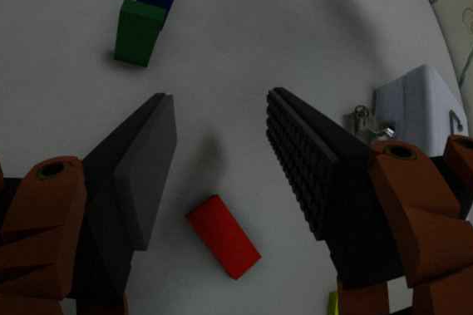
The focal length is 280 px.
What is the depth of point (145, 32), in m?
0.114
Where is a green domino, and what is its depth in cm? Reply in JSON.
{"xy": [139, 31], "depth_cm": 11.3}
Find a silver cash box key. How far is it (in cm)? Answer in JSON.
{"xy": [356, 119], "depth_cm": 19.0}
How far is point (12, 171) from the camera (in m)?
0.105
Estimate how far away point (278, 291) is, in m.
0.140
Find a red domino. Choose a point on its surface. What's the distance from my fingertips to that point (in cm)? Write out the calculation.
Where the fingertips would meet: pixel (220, 116), depth ≈ 11.0 cm
Red domino: pixel (231, 247), depth ≈ 12.9 cm
Ahead = object depth − fingertip depth = 12.9 − 11.0 = 1.9 cm
Right of the fingertips ≈ 0.6 cm
Down from the fingertips ≈ 6.3 cm
Straight-line distance = √(ahead² + right² + down²) = √(1.9² + 0.6² + 6.3²) = 6.6 cm
